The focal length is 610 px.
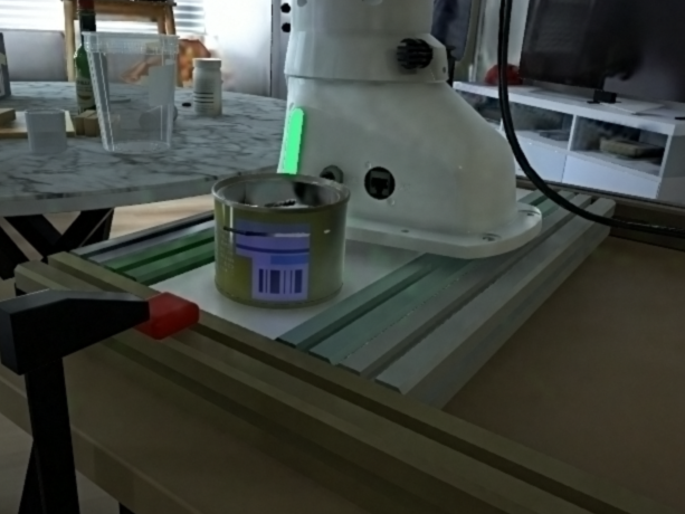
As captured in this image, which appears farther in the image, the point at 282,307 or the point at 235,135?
the point at 235,135

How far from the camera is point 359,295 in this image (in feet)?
1.191

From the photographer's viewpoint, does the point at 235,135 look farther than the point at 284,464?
Yes

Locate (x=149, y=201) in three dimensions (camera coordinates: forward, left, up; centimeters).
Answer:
(60.5, 19.6, 5.6)

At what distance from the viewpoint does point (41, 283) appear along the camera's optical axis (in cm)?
35.8

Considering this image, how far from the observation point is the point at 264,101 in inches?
50.35

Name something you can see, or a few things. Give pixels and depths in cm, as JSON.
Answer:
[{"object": "large plastic cup", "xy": [123, 92], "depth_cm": 69.0}, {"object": "white jar", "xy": [205, 107], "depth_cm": 102.3}, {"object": "small plastic container", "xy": [44, 129], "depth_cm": 69.3}]

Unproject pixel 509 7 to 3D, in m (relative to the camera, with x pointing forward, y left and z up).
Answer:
(0.528, -0.144, 0.216)

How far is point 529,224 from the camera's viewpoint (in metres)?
0.450

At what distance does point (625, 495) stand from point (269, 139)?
0.728 meters

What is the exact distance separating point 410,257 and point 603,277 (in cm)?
18.5

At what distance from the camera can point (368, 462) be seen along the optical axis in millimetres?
243

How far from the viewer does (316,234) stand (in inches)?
13.49

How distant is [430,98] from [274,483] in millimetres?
284

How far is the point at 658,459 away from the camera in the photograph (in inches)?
11.81

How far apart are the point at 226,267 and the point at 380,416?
13.9cm

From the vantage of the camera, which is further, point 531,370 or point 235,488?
point 531,370

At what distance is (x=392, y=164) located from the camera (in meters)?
0.426
